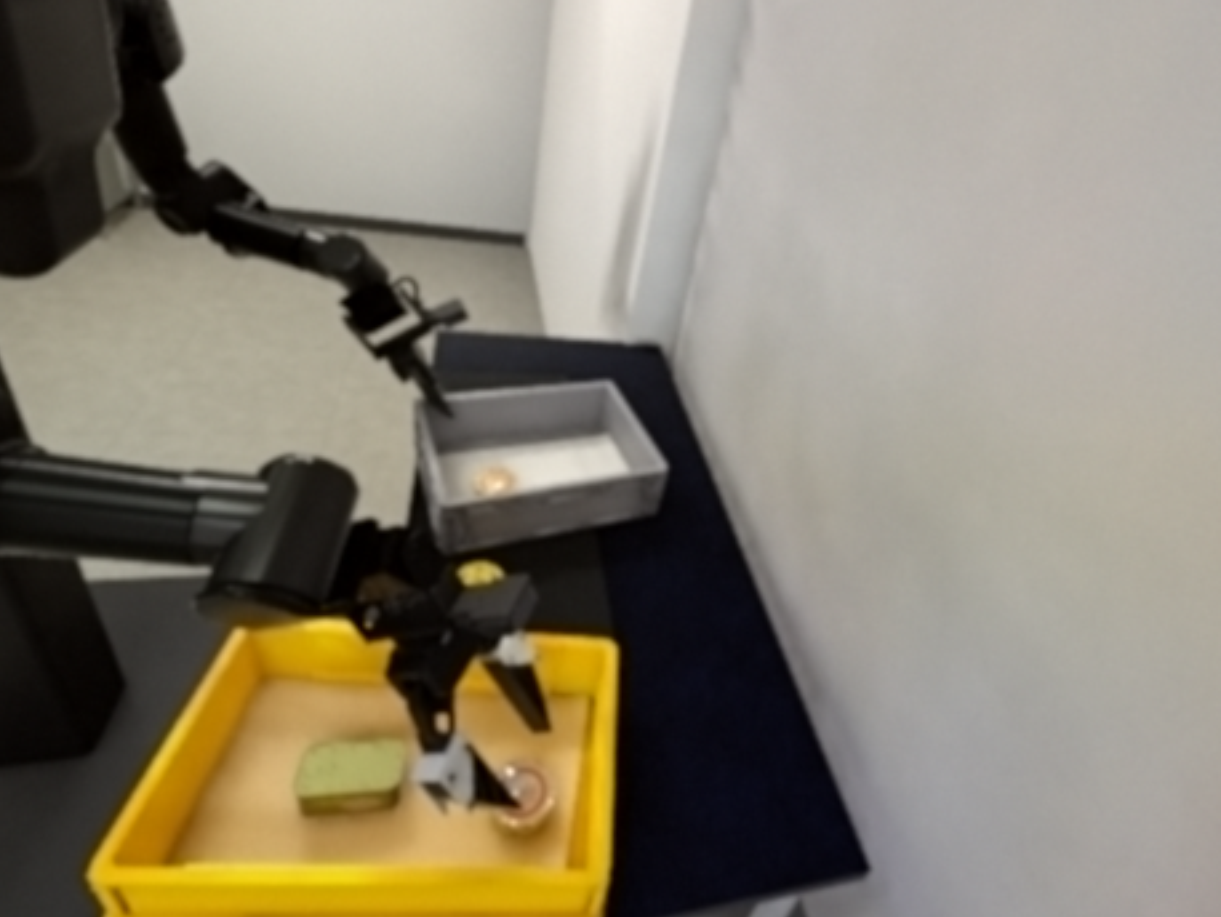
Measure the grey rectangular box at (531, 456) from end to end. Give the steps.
True size ≈ 41.2 cm
Endpoints: (421, 478), (645, 434)
Apparent size = √((645 − 421)² + (478 − 434)²) = 228 px
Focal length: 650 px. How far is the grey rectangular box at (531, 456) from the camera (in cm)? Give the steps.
Distance from the camera = focal length × true size ÷ apparent size = 650 × 41.2 ÷ 228 = 117.5 cm
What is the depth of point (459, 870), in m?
0.618
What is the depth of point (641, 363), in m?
1.714
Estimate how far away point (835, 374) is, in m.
1.015
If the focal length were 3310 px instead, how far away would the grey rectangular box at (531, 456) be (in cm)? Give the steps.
Distance from the camera = focal length × true size ÷ apparent size = 3310 × 41.2 ÷ 228 = 598.1 cm
